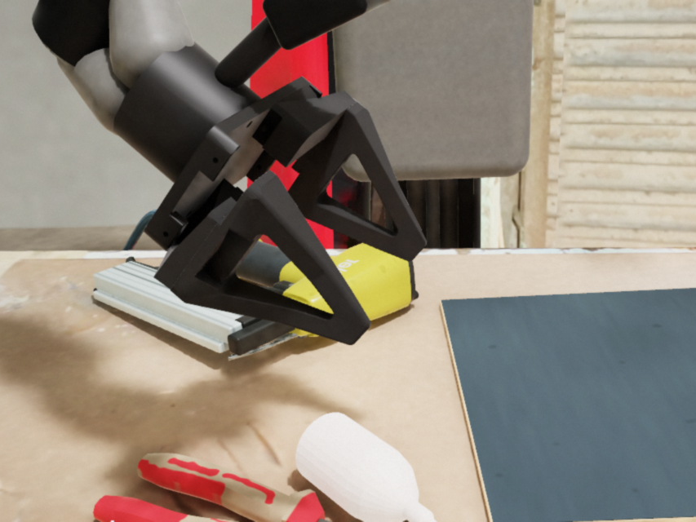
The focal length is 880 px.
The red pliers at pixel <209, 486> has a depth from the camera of 18.1 inches.
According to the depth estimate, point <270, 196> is 13.5 inches from the camera.
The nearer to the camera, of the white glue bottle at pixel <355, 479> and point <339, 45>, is the white glue bottle at pixel <355, 479>.
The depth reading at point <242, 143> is 15.6 inches.
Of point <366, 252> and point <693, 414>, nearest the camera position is point <693, 414>.
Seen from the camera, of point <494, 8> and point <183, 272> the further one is point <494, 8>.
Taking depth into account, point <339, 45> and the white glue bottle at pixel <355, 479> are 16.8 inches apart.
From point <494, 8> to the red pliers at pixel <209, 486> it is 18.0 inches.
